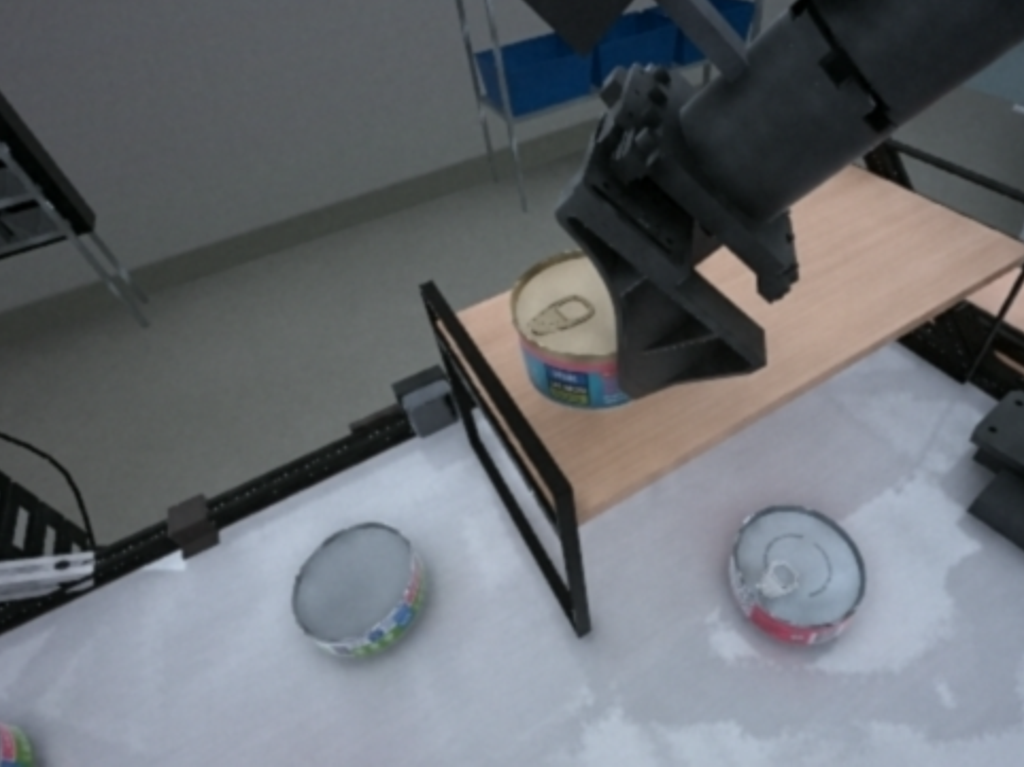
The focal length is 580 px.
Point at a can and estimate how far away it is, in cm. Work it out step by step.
Pixel: (782, 625)
Edge pixels: (766, 633), (825, 516)
Apparent span = √((825 − 766)² + (633 − 516)²) = 131 px
Actual span ≈ 9.0 cm
Distance from the camera = focal length × actual span / apparent span = 580 × 9.0 / 131 = 39.8 cm
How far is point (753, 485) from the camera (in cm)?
47.2
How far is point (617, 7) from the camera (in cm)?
15.9
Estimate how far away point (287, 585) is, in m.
0.44
